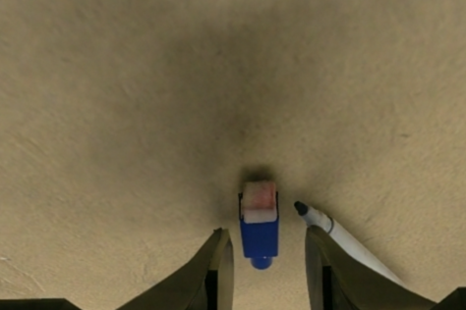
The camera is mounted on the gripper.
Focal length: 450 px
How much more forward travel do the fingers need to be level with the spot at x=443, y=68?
0.009 m

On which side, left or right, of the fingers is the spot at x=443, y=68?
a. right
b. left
a. right

